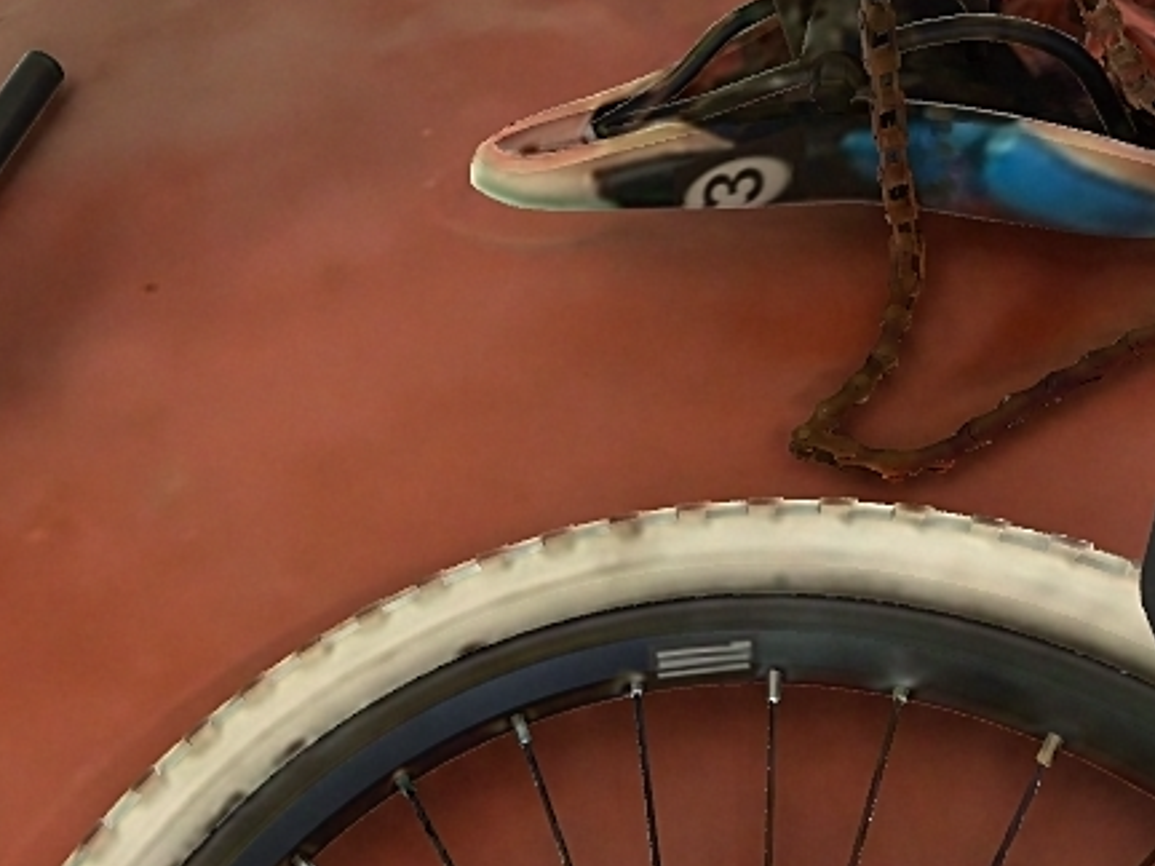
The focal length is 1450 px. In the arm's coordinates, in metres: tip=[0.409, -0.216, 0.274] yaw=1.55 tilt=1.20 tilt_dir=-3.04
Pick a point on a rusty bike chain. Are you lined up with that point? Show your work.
Rusty bike chain: pixel (1011, 412)
Spot straight below the gripper: below the image
Offset right in the image ≈ 0.092 m
Offset up in the image ≈ 0.220 m
Image right, in the arm's axes = (cos(yaw), sin(yaw)) = (cos(1.55), sin(1.55)) = (0.021, 1.000)
Image up, in the arm's axes = (-sin(yaw), cos(yaw)) = (-1.000, 0.021)
Move = offset right × image right + offset up × image up = 0.092 × (0.021, 1.000) + 0.220 × (-1.000, 0.021) = (-0.218, 0.097) m
Goal = tip + move = (0.409, -0.216) + (-0.218, 0.097) = (0.191, -0.119) m
Distance to move = √((-0.218)² + 0.097²) = 0.239 m
Lined up (within 0.02 m)? 0.239 ≥ 0.02, so no
